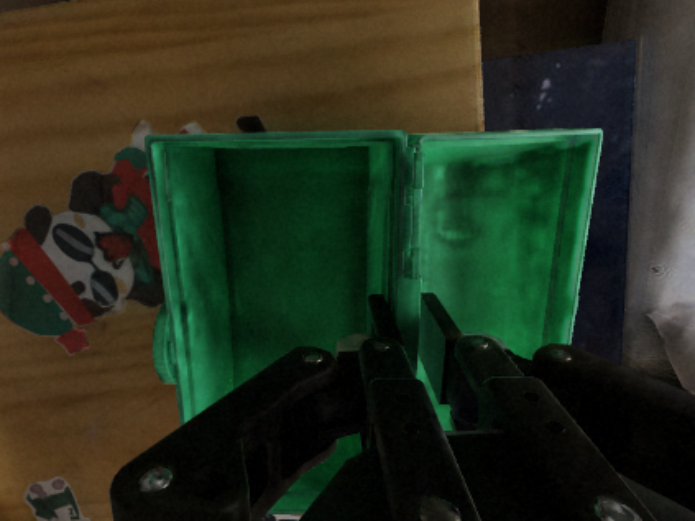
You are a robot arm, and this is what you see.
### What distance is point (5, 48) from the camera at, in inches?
7.3 in

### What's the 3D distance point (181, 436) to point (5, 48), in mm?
200 mm

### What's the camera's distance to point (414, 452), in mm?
76 mm

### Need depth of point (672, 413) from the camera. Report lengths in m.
0.097 m

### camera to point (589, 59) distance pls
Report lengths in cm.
70.4 cm

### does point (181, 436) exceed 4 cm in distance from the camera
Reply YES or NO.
YES

